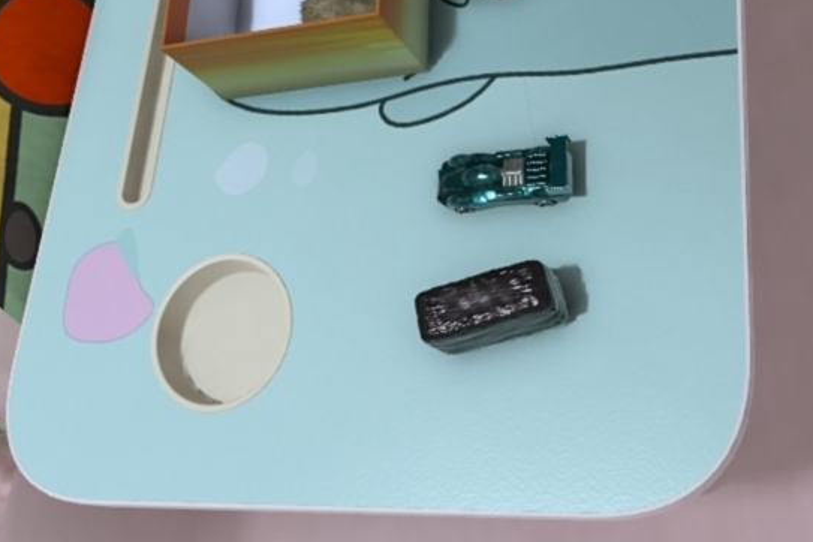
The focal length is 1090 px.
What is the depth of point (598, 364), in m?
0.504
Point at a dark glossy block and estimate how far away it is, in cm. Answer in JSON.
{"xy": [520, 312], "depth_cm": 48.4}
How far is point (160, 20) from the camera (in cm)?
67.8
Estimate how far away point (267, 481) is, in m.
0.534
